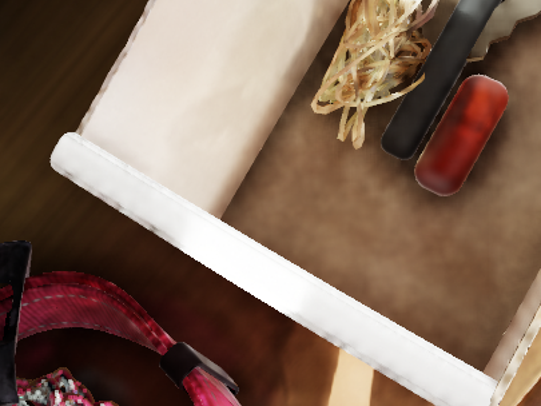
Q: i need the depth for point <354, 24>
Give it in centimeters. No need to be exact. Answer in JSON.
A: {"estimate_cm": 20}
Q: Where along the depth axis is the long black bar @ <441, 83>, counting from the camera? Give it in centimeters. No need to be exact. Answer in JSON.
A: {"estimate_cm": 20}
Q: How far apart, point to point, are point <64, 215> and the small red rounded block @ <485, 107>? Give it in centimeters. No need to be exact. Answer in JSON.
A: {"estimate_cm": 12}
